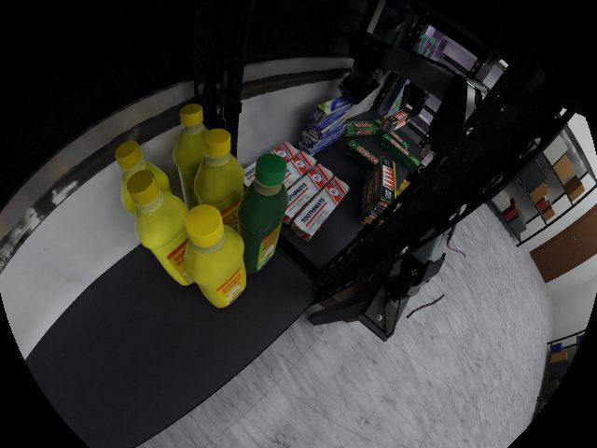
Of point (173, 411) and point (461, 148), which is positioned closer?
point (461, 148)

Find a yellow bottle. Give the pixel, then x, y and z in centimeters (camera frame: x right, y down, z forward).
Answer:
(202, 263), at (-9.2, 3.8, 18.6)

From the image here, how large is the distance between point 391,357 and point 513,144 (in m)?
1.35

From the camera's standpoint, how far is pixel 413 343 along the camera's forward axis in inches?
42.95

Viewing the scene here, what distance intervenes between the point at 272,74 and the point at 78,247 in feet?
1.69

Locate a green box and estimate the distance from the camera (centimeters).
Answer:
(367, 161), 62.9 centimeters

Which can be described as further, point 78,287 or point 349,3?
point 349,3

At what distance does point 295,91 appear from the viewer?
0.46 metres

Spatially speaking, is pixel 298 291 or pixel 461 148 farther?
pixel 298 291

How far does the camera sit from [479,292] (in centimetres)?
142.2

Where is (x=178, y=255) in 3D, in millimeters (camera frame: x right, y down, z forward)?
(-171, 45, 266)

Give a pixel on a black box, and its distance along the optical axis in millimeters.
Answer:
[400, 116], 567 millimeters

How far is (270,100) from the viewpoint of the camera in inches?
16.58

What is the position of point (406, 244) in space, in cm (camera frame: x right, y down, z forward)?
(10.9, 2.0, 19.4)

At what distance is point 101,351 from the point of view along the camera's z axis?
0.24m

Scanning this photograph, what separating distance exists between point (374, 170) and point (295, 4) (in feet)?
1.58

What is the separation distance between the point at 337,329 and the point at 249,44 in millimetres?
1240

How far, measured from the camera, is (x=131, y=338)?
280mm

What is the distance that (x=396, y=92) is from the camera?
899mm

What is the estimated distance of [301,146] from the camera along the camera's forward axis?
0.60 m

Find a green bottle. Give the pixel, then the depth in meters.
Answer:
(263, 215), 0.243 meters
